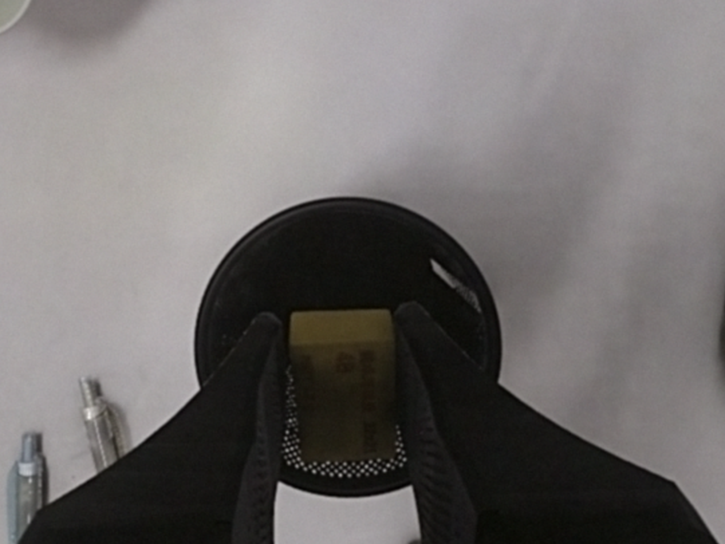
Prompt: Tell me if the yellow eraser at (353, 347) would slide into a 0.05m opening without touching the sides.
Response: Yep.

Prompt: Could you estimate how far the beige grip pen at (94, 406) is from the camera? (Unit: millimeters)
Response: The beige grip pen at (94, 406) appears at a camera distance of 250mm.

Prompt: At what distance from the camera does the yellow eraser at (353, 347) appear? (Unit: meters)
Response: From the lens, the yellow eraser at (353, 347) is about 0.108m away.

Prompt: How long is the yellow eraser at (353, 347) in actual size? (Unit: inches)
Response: The object referred to as the yellow eraser at (353, 347) is roughly 1.3in long.

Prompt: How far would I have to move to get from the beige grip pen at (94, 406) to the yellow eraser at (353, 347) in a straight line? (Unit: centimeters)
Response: The estimated distance from the yellow eraser at (353, 347) to the beige grip pen at (94, 406) is 18.7cm.

